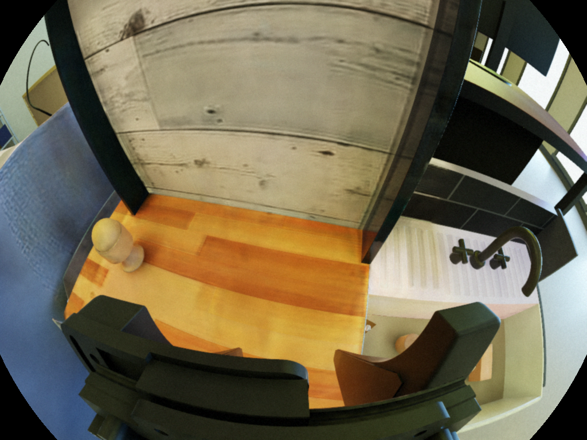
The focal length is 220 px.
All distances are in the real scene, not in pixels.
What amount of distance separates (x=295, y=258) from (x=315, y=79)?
0.182 meters

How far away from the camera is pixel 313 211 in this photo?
26.3cm

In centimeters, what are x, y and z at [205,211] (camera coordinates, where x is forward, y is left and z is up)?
(28.5, 11.9, 1.2)

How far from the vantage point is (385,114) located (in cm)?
14.6

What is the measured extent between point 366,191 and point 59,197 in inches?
17.75

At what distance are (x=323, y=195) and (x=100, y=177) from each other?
1.306ft

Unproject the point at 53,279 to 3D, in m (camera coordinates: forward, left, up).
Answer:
(0.202, 0.396, -0.098)

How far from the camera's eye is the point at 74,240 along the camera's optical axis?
0.250 meters

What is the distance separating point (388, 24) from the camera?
0.298 feet

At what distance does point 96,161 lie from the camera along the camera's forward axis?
281 mm

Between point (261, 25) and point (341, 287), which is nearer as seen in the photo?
point (261, 25)

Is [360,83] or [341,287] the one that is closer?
[360,83]

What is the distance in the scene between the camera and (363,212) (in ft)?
0.802

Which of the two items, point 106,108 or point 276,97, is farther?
point 106,108

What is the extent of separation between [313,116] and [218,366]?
17.3cm

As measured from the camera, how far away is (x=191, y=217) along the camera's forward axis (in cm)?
27.9

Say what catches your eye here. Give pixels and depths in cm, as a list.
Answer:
- egg [104,240]: 17.7 cm

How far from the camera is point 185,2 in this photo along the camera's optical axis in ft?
0.298
